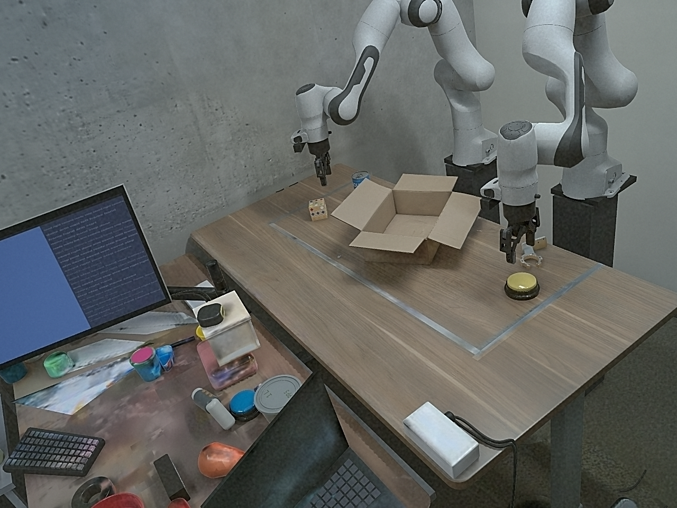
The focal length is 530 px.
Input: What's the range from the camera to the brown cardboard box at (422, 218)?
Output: 1.79m or so.
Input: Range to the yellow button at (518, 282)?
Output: That's 1.35m.
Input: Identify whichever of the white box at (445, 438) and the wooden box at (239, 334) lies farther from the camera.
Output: The wooden box, I'd say.
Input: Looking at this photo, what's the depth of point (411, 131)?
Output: Around 2.54m.
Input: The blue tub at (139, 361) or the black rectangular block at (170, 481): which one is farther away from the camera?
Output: The blue tub is further away.
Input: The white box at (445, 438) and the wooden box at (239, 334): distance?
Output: 0.62m
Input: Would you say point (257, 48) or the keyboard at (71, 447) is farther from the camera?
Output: The farther one is point (257, 48).
